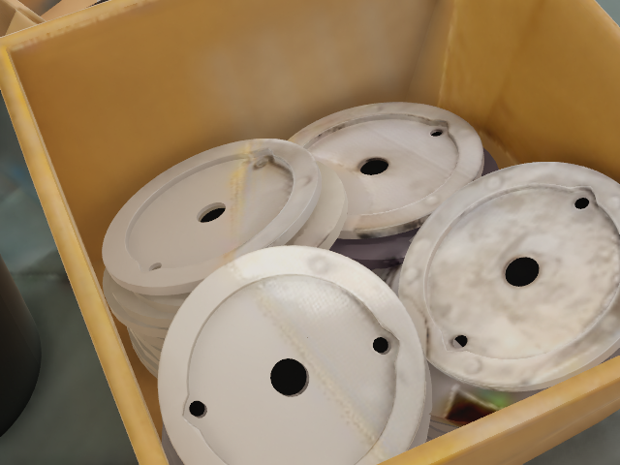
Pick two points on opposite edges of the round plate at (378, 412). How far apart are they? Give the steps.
Actual size ≈ 8.9 cm
Edges: (160, 355), (424, 355)
Size in pixels = 424 - 160 = 264 px
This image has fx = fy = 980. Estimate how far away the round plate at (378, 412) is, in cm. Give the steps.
Depth = focal length × actual size / size in pixels = 980 × 8.9 / 264 = 33.0 cm
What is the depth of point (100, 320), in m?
0.272
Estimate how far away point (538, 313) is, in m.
0.331
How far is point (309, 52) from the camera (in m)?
0.409
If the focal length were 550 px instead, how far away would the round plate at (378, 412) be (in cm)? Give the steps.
Depth = focal length × actual size / size in pixels = 550 × 8.9 / 264 = 18.5 cm
